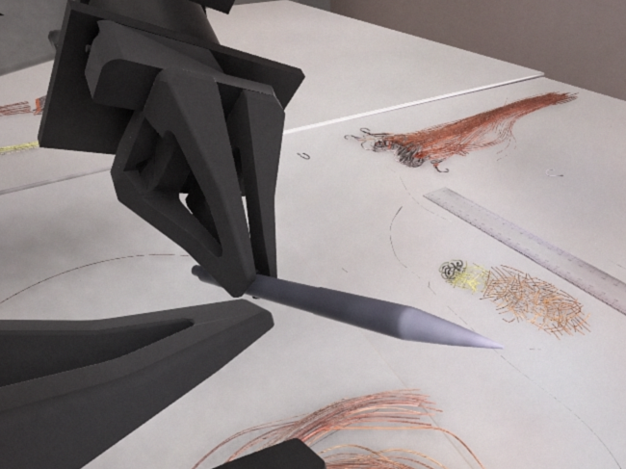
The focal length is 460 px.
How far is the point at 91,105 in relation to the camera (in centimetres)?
19.2

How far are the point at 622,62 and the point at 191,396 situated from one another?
6.088 ft

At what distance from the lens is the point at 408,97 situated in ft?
2.489

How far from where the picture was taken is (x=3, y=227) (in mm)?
485

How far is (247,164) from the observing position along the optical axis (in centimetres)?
18.3

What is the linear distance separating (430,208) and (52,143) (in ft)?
1.180

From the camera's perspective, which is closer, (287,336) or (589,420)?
(589,420)

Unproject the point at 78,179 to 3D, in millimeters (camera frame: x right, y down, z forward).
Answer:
(-283, -66, 571)

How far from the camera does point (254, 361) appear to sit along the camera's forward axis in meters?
0.318

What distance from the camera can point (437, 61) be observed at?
94.1 cm

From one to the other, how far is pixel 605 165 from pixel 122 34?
0.554m

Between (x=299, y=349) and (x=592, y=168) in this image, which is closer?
(x=299, y=349)

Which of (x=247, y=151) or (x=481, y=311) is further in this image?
(x=481, y=311)

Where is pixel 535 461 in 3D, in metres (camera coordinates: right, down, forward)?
(0.123, 0.126, 0.247)

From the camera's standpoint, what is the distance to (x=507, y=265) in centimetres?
39.0

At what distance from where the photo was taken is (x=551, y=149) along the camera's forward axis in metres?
0.578
